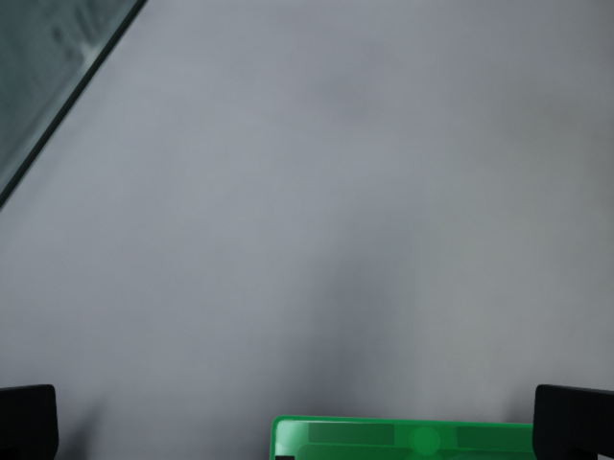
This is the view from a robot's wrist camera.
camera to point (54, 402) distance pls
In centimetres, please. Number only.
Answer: 11.4
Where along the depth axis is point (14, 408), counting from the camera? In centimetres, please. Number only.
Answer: 9.9
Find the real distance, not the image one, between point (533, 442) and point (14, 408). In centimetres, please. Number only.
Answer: 10.1
